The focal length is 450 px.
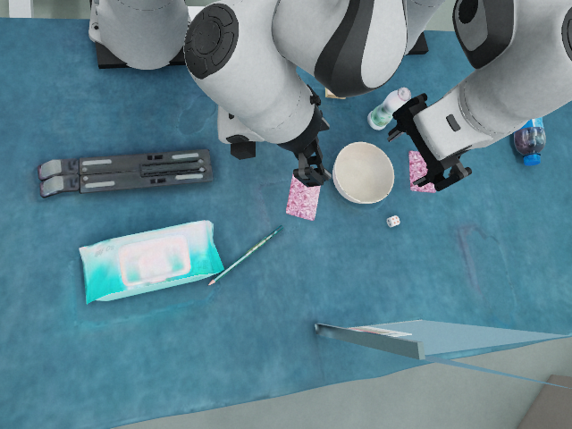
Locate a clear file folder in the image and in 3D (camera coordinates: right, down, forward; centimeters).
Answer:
[446,337], at (21.3, 16.4, 61.3)

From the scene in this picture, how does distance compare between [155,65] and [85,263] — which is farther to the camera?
[155,65]

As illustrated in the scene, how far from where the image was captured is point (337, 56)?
40.9 centimetres

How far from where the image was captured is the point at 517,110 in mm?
498

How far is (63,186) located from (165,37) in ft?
0.984

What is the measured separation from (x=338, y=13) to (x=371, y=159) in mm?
484

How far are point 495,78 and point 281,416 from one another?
1240 millimetres

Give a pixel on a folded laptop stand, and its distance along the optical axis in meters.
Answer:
(55, 171), 0.711 meters

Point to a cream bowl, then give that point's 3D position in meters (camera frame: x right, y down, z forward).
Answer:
(371,183), at (0.162, -0.059, 0.870)

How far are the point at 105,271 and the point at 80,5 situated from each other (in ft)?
4.221

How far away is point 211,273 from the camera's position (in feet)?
2.342

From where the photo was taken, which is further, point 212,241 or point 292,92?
point 212,241

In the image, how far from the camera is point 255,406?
141.2cm

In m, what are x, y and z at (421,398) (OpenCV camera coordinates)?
(0.463, 0.630, 1.575)

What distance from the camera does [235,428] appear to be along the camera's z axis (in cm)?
138.1

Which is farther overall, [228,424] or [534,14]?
[228,424]

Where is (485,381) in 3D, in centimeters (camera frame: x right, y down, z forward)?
(71.5, 59.8, 165.9)

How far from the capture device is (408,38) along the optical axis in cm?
91.4

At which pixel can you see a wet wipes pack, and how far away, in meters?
[110, 259], 0.673 meters

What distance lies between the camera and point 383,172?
0.856 m

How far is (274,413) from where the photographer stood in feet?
4.673
